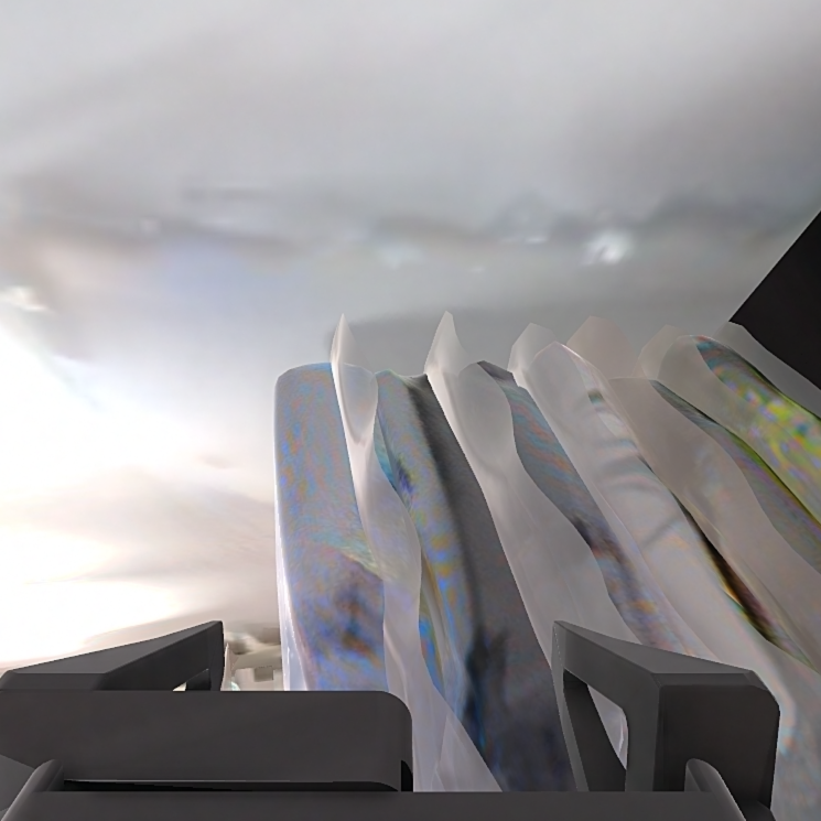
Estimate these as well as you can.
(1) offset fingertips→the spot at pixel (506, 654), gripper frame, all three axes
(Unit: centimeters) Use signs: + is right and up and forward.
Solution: 3.3, -1.2, 1.7
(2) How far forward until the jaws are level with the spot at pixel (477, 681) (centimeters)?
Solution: 1.3
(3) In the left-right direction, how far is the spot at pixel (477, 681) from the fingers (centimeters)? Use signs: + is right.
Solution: 2.5
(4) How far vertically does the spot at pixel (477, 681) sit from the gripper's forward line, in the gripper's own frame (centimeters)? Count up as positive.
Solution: -1.9
